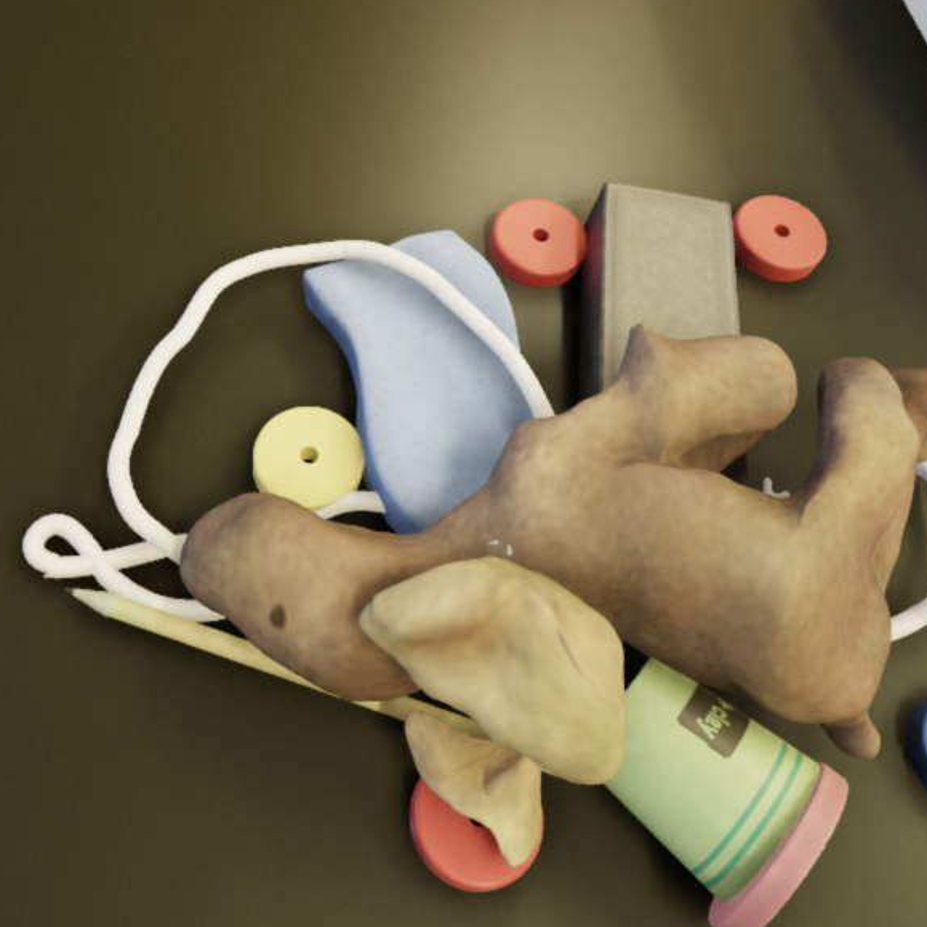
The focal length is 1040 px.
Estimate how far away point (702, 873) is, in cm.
27.5
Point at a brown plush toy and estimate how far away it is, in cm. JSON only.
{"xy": [660, 514], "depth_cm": 27.5}
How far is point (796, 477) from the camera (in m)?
0.369
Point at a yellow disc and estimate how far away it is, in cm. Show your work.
Position in the image: (313, 441)
Endpoints: (258, 438), (361, 475)
Apparent size = sqrt((361 - 258)^2 + (475 - 438)^2) = 109 px
Actual size: about 3.6 cm
Distance = focal length * actual size / apparent size = 1040 * 3.6 / 109 = 34.3 cm
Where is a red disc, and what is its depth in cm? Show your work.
Position in the image: (527, 226)
Endpoints: (494, 222), (579, 264)
Apparent size = sqrt((579 - 494)^2 + (264 - 222)^2) = 95 px
Actual size: about 3.6 cm
Distance = focal length * actual size / apparent size = 1040 * 3.6 / 95 = 39.4 cm
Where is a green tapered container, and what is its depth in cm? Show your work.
Position in the image: (746, 780)
Endpoints: (656, 837), (739, 711)
Apparent size = sqrt((739 - 656)^2 + (837 - 711)^2) = 151 px
Actual size: about 4.1 cm
Distance = focal length * actual size / apparent size = 1040 * 4.1 / 151 = 28.2 cm
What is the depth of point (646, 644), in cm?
29.3
